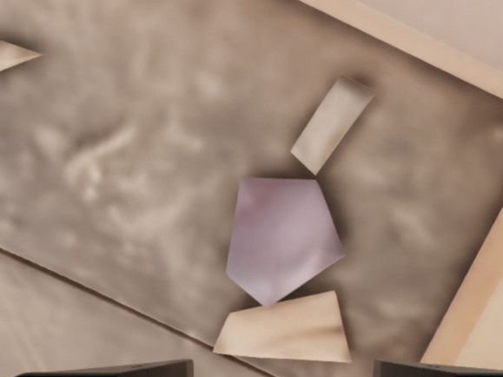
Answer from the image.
How wide must the gripper open to fit around the splinter at 330,129? Answer in a sentence.
=> I'd say 1.4 centimeters.
Please tell me the depth of the tan chip as seen from the camera. Answer in a sentence.
=> The camera is 23.0 centimeters from the tan chip.
Let's figure out how wide the tan chip is. Tell me briefly.
=> Around 2.5 centimeters across.
Jaw opening for the flat purple scrap? Tell me briefly.
=> Probably around 4.4 centimeters.
